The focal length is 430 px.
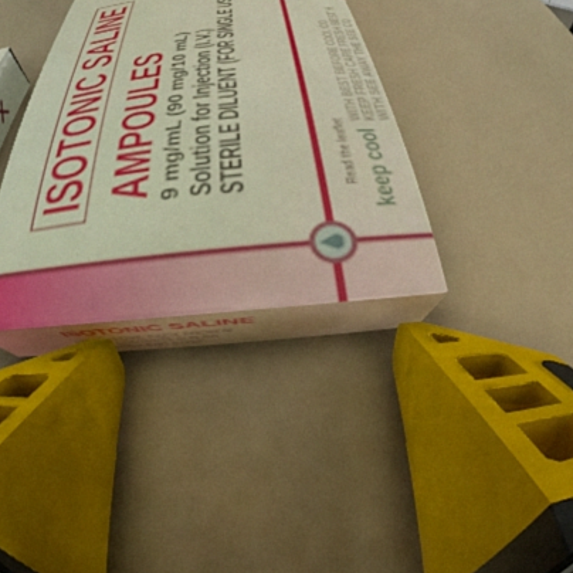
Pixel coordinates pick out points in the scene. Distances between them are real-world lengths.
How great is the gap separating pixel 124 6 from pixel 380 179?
0.416ft

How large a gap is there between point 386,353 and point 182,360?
0.053 m

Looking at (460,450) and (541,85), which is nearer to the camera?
(460,450)

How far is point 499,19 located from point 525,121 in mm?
86

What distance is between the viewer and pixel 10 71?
0.439ft

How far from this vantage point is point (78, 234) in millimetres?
93

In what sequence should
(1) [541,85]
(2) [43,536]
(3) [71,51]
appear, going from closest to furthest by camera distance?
(2) [43,536], (3) [71,51], (1) [541,85]

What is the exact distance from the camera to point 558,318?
0.366ft

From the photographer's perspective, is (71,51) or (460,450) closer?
(460,450)

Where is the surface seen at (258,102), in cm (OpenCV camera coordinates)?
(-0.7, -5.1, 11.0)

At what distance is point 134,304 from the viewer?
0.086 metres

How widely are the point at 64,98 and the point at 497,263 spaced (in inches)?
5.64

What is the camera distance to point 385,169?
0.101 meters

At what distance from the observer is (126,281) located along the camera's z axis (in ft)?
0.288

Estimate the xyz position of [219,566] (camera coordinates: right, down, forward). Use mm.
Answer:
(-15, 67, 85)

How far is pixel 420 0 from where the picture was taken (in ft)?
0.586

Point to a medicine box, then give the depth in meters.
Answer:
(189,74), 0.115 meters

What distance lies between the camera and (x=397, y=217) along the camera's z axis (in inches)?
3.75
